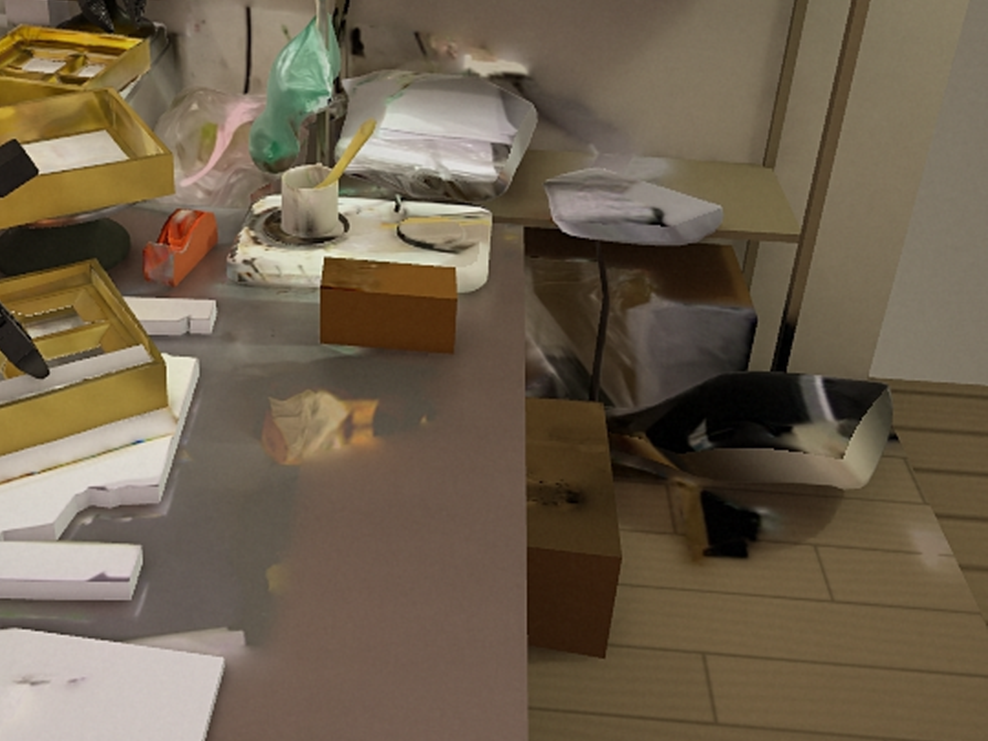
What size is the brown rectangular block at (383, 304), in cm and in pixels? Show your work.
Actual size ≈ 16.8 cm
Edges: (320, 299), (457, 311)
Size in the image = sqrt((457 - 320)^2 + (311 - 299)^2) = 138 px
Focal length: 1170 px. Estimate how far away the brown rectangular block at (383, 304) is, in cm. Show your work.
Distance = focal length * actual size / size in the image = 1170 * 16.8 / 138 = 142.4 cm
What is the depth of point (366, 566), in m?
1.13
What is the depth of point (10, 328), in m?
1.16
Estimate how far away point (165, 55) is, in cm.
246.8
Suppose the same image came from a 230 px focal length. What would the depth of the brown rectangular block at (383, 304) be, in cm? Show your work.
Distance = focal length * actual size / size in the image = 230 * 16.8 / 138 = 28.0 cm
